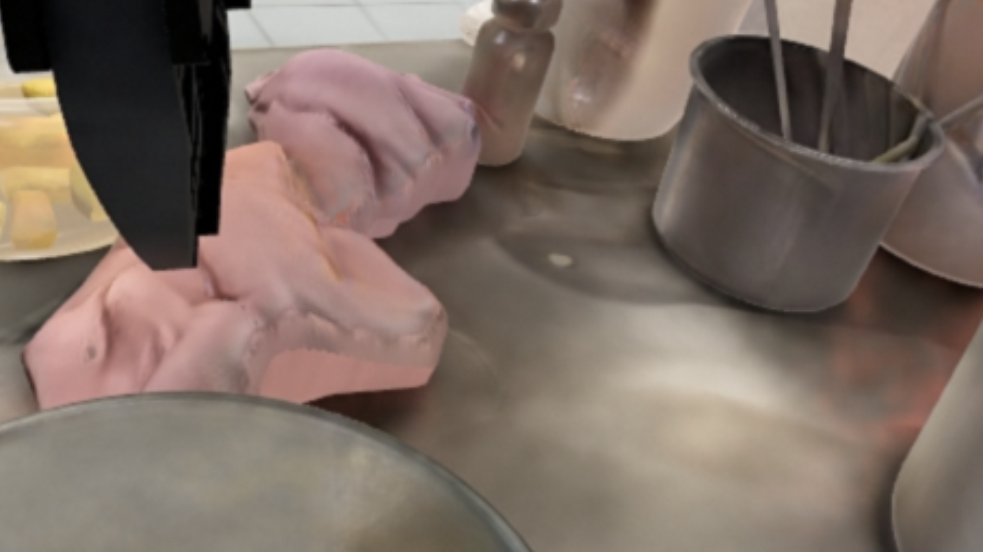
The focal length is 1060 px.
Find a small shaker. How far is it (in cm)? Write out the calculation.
Pixel: (496, 57)
Opposite edges: (470, 57), (543, 81)
Apparent span = √((543 − 470)² + (81 − 57)²) = 77 px
Real span ≈ 3.8 cm
Depth = focal length × real span ÷ apparent span = 1060 × 3.8 ÷ 77 = 52.3 cm
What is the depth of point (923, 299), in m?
0.53
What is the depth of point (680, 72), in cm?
55.7
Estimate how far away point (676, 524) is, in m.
0.37
